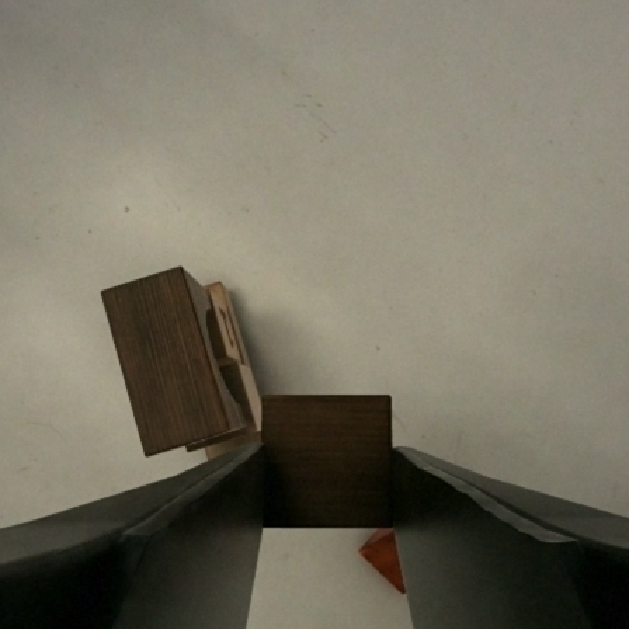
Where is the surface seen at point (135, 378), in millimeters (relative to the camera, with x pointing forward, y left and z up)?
(142, 61, -22)

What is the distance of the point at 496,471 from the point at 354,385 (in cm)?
8.3

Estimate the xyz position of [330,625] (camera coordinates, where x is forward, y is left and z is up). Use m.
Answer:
(0.188, -0.008, -0.152)

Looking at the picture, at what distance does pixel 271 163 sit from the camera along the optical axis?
242mm

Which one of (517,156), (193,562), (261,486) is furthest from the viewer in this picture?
(517,156)

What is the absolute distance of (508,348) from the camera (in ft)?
0.71

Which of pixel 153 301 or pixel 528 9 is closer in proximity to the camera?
pixel 153 301

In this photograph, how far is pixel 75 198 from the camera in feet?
0.79

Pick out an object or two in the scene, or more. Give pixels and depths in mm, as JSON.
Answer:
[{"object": "dark brown wooden block", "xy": [167, 396], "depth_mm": 140}]

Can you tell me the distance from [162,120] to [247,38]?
0.220ft

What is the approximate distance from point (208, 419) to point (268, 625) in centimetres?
12.8

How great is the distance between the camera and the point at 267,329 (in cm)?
22.2

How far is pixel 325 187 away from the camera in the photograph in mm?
238

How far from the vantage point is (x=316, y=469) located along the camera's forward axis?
91 mm

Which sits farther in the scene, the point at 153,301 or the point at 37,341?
the point at 37,341

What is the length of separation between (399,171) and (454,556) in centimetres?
21.7

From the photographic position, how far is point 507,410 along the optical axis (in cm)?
20.9

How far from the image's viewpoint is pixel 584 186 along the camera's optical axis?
0.23 metres
